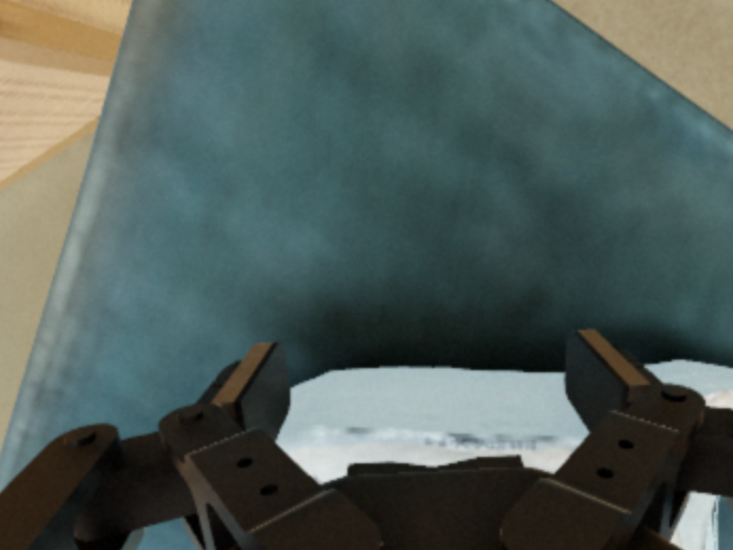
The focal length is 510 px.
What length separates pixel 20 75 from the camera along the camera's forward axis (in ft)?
1.98

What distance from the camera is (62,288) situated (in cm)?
19.0

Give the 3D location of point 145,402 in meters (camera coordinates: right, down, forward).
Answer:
(-0.079, 0.049, 0.199)

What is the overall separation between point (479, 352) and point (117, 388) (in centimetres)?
13.3

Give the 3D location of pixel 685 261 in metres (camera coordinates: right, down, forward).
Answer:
(0.110, -0.005, 0.162)

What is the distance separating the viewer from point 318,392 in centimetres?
16.7

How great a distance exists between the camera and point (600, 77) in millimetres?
151

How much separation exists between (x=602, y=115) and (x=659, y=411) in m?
0.10

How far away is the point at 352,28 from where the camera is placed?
156 mm

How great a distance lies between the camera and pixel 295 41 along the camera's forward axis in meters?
0.16

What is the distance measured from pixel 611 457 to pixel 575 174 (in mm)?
110

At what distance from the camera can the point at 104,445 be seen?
102mm

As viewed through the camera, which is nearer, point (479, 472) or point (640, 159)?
point (479, 472)

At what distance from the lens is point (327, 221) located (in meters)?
0.17

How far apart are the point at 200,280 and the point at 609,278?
14.0 centimetres

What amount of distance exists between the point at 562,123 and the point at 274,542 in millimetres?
143

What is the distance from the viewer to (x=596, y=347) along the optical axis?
0.408 ft

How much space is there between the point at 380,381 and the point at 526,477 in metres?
0.09

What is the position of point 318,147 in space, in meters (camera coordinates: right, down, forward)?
(-0.013, -0.039, 0.167)
